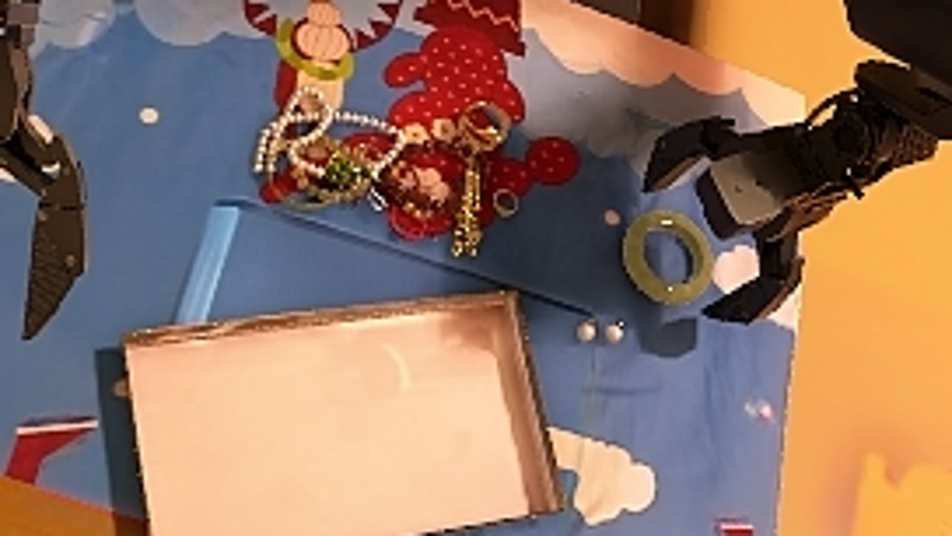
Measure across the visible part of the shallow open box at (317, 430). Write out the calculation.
Real size ≈ 30.6 cm
Edges: (137, 458), (541, 396)
Apparent size = √((541 - 137)² + (458 - 396)²) = 409 px
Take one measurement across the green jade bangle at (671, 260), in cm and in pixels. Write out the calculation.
Real size ≈ 8.2 cm
Edges: (633, 222), (703, 292)
Apparent size = √((703 - 633)² + (292 - 222)²) = 99 px
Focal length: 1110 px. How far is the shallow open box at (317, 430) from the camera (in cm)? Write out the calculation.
Depth = focal length × real size / apparent size = 1110 × 30.6 / 409 = 83.0 cm
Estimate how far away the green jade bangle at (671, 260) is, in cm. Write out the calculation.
Depth = focal length × real size / apparent size = 1110 × 8.2 / 99 = 91.9 cm
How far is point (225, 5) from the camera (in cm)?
88.0
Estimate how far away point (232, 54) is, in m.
0.869
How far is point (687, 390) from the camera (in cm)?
90.6
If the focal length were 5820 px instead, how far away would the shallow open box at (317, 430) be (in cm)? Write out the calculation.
Depth = focal length × real size / apparent size = 5820 × 30.6 / 409 = 435.4 cm
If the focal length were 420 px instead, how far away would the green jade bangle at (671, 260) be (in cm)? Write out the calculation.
Depth = focal length × real size / apparent size = 420 × 8.2 / 99 = 34.8 cm
